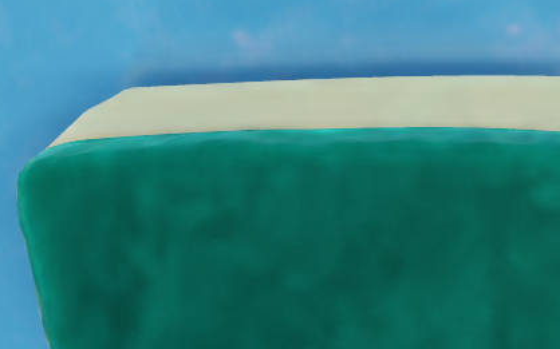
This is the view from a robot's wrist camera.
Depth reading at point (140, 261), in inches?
3.4
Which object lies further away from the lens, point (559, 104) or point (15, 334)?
point (15, 334)
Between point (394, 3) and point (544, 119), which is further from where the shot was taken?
point (394, 3)
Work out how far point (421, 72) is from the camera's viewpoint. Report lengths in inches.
4.5
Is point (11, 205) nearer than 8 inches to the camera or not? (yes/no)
Yes.
